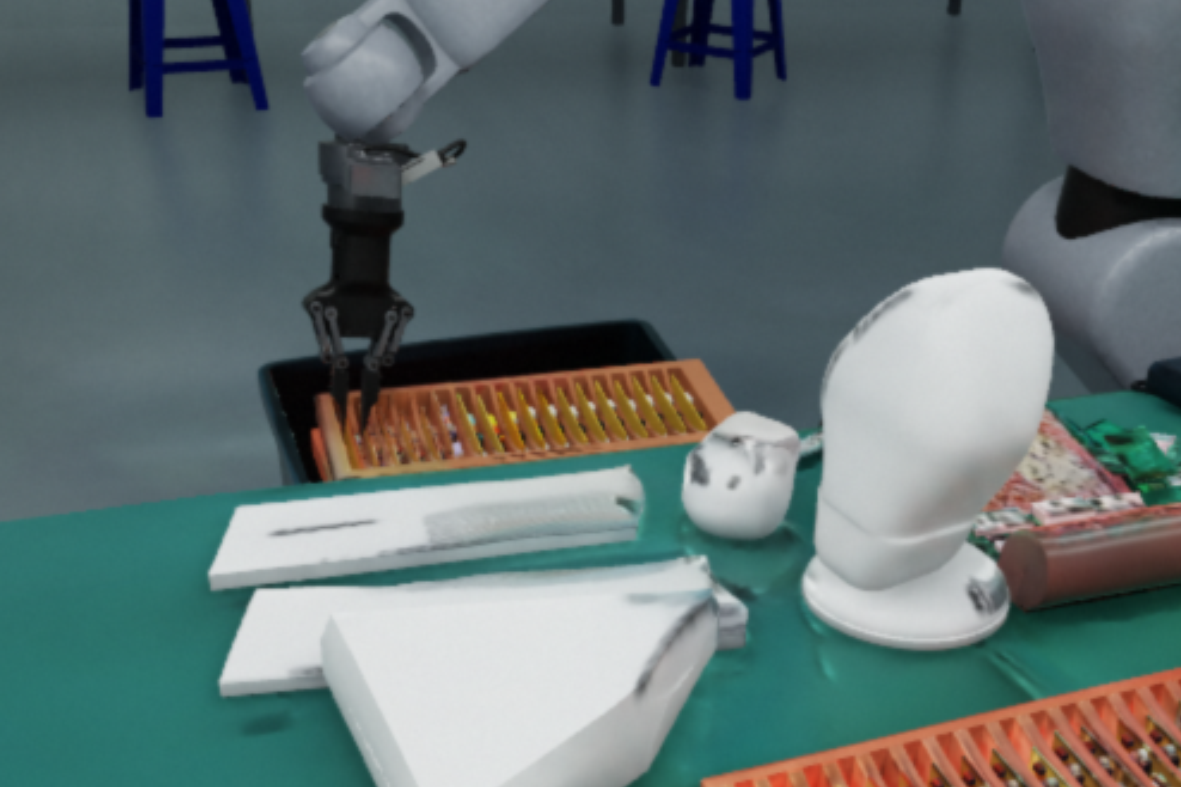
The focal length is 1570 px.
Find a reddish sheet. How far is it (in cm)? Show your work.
Position in the image: (1031, 556)
Edges: (1125, 509), (1140, 592)
Span in the image = √((1140 − 1125)² + (592 − 509)²) = 84 px
Actual span ≈ 5.2 cm
Distance = focal length × actual span ÷ span in the image = 1570 × 5.2 ÷ 84 = 97.2 cm
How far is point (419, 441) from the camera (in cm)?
143.1
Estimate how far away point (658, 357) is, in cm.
167.0
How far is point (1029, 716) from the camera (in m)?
0.792
